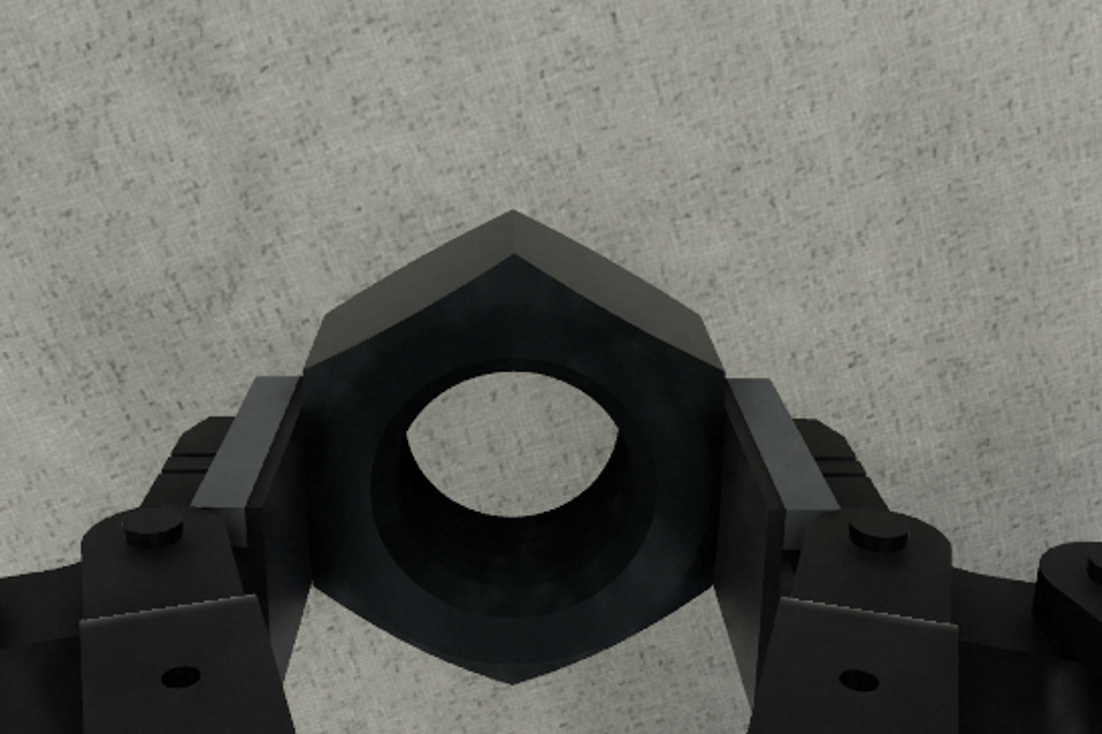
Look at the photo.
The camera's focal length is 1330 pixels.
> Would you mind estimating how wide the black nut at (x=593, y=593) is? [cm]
approx. 4.5 cm
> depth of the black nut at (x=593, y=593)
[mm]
approx. 150 mm
